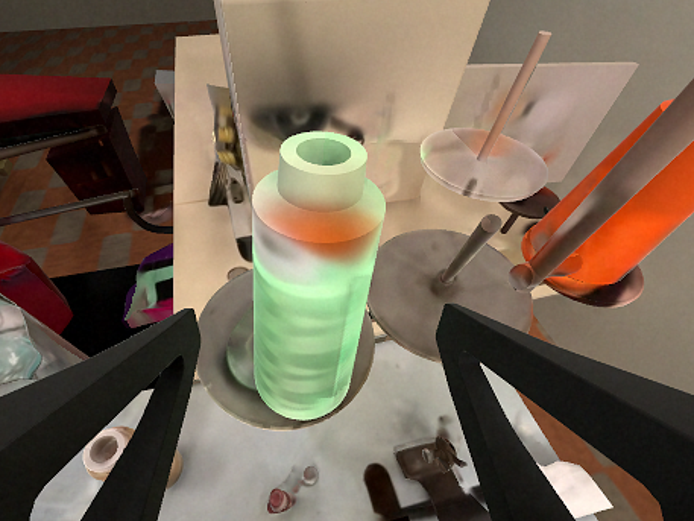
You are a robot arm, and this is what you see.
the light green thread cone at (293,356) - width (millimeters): 38
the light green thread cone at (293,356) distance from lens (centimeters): 11.8
